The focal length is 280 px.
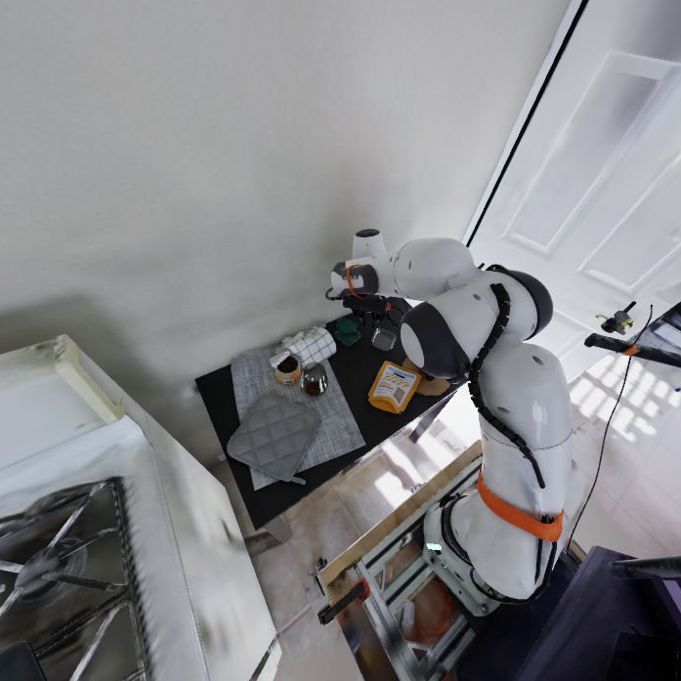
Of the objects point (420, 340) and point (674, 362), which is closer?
point (420, 340)

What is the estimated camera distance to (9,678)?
19.6 cm

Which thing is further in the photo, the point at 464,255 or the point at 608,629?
the point at 608,629

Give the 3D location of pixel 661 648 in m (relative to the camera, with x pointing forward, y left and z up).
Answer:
(0.508, -0.590, -0.569)

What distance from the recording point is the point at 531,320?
36.9 centimetres

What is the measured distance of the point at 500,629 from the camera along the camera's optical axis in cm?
58.6

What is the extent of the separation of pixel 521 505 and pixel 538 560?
0.070 m

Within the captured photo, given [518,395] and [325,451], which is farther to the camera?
[325,451]

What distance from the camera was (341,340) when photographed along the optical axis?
3.622ft

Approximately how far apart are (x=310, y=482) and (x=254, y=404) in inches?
11.52

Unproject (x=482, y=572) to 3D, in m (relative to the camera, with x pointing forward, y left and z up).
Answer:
(0.399, -0.198, -0.329)

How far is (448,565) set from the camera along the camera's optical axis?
64.3 centimetres

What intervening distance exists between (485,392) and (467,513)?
1.111 ft

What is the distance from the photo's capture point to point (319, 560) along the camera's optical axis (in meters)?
1.224

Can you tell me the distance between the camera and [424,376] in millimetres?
1022

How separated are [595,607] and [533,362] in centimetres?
63.8

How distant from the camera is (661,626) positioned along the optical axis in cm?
54.7
